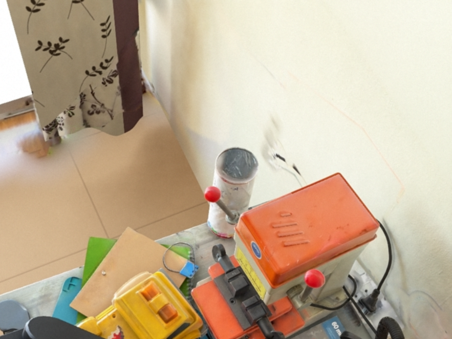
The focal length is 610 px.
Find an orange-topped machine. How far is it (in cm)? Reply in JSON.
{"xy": [321, 245], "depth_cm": 90.2}
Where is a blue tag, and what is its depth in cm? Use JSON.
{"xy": [189, 273], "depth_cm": 116.5}
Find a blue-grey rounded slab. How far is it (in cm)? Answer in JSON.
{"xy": [3, 310], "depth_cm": 114.4}
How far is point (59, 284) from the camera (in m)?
1.185
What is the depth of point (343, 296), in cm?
114.5
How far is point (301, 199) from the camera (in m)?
0.941
